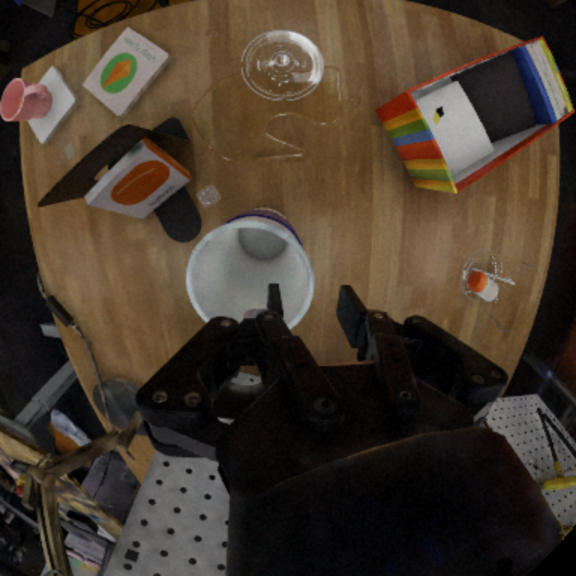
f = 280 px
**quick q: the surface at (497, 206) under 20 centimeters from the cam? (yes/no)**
No.

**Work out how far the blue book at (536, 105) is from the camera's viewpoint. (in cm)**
19.9 centimeters.

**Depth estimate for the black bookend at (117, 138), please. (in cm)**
16.1 centimeters.

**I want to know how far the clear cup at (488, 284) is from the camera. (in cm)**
29.5 centimeters.

